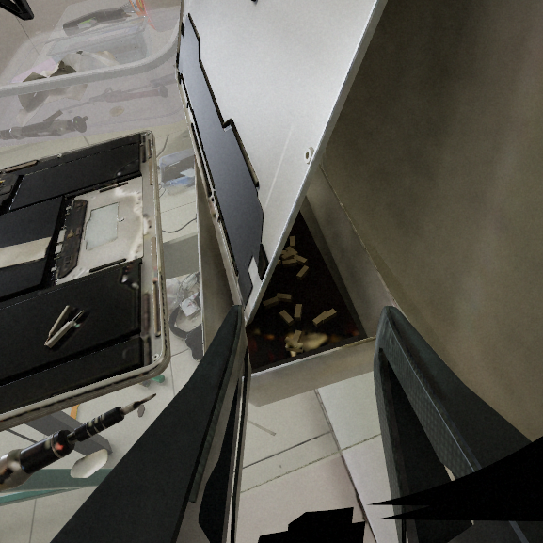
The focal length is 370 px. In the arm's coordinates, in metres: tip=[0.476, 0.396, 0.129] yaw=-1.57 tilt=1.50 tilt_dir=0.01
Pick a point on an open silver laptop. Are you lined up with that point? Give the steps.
Open silver laptop: pixel (132, 327)
Going straight down, the gripper lands at: (331, 420)
Error right in the image ≈ -0.114 m
Error up in the image ≈ 0.057 m
Image right, in the arm's axes = (cos(yaw), sin(yaw)) = (cos(-1.57), sin(-1.57)) = (0.001, -1.000)
Image up, in the arm's axes = (-sin(yaw), cos(yaw)) = (1.000, 0.001)
Move = error right × image right + error up × image up = -0.114 × (0.001, -1.000) + 0.057 × (1.000, 0.001) = (0.057, 0.114) m
New position = tip + move = (0.476, 0.396) + (0.057, 0.114) = (0.533, 0.510) m
Length of the move = √(0.057² + 0.114²) = 0.127 m
Lined up (within 0.02 m)? 0.127 ≥ 0.02, so no
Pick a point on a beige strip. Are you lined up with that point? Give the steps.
Beige strip: pixel (25, 248)
Going straight down, the gripper lands at: (331, 420)
Error right in the image ≈ -0.229 m
Error up in the image ≈ 0.140 m
Image right, in the arm's axes = (cos(yaw), sin(yaw)) = (cos(-1.57), sin(-1.57)) = (0.001, -1.000)
Image up, in the arm's axes = (-sin(yaw), cos(yaw)) = (1.000, 0.001)
Move = error right × image right + error up × image up = -0.229 × (0.001, -1.000) + 0.140 × (1.000, 0.001) = (0.140, 0.229) m
New position = tip + move = (0.476, 0.396) + (0.140, 0.229) = (0.616, 0.625) m
Length of the move = √(0.140² + 0.229²) = 0.268 m
Lined up (within 0.02 m)? 0.268 ≥ 0.02, so no
